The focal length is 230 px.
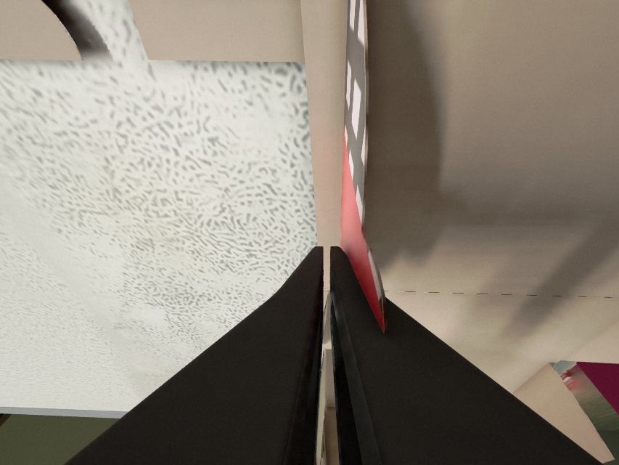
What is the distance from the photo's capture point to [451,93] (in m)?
0.057

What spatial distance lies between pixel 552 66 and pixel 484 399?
0.253ft

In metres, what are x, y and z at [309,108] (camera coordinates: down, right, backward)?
(-0.034, 0.001, -0.063)

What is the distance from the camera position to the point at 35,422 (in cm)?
110.9

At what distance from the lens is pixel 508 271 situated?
108mm

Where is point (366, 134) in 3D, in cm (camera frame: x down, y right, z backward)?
(-1.5, 0.9, -3.5)

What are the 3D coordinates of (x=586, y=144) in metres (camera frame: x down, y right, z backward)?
(-0.027, 0.084, -0.063)

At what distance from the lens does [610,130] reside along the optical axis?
0.198 feet

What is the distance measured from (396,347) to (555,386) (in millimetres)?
241

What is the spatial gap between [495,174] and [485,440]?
8.3 cm

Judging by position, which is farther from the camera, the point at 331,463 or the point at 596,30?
the point at 331,463

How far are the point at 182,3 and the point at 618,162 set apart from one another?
141mm

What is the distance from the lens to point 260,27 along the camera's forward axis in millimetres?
69

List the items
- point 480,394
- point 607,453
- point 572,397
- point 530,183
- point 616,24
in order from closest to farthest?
point 480,394, point 616,24, point 530,183, point 607,453, point 572,397

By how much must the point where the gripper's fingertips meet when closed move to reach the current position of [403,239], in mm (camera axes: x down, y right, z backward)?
(-7, 35, -21)

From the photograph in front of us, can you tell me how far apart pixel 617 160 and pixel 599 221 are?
0.097 ft

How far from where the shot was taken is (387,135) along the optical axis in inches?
2.62

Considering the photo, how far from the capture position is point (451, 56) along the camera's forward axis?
5.2 centimetres

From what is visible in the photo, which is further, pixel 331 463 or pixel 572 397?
pixel 331 463

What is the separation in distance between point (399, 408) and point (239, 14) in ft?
0.314

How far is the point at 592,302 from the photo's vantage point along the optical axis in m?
0.120

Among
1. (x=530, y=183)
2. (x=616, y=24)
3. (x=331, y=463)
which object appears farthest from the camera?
(x=331, y=463)

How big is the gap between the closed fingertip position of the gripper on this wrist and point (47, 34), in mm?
112

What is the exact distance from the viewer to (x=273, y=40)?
0.070 m

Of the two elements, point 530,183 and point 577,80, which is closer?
point 577,80

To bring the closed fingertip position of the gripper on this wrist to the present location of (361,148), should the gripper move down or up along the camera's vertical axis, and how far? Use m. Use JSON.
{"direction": "up", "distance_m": 0.023}

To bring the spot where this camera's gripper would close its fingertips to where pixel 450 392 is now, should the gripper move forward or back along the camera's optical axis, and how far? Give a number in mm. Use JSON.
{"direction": "back", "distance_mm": 57}
